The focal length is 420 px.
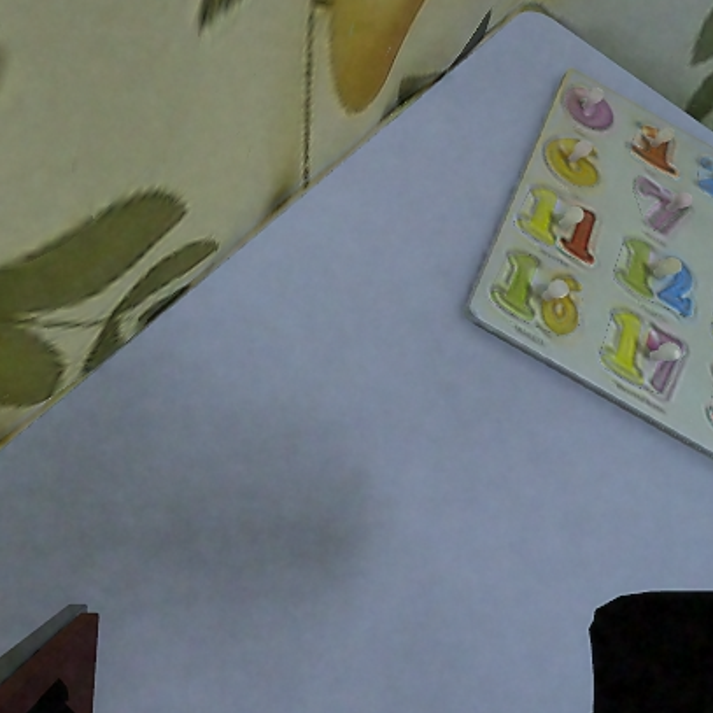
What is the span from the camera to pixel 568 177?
0.24 meters

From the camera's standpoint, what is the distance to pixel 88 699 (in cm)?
7.5

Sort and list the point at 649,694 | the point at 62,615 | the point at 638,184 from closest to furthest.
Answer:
the point at 649,694
the point at 62,615
the point at 638,184

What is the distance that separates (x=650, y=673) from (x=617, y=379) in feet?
0.72

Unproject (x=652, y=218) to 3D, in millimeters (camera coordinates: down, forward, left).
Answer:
(-86, 244, -168)

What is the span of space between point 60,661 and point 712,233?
33.9 cm

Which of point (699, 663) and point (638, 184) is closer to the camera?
point (699, 663)

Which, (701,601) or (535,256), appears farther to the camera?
(535,256)

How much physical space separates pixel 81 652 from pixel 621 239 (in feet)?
0.90

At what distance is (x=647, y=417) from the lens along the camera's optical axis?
20.3 centimetres

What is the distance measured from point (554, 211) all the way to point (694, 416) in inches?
4.70

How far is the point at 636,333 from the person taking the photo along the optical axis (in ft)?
0.70

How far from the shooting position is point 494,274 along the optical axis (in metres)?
0.20

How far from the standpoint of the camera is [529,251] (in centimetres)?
21.3

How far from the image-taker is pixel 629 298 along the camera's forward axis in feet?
0.72

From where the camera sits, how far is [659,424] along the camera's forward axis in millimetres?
204

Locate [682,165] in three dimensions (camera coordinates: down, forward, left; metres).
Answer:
(-0.127, 0.267, -0.204)

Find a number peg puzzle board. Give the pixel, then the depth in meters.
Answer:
(694,370), 0.217 meters
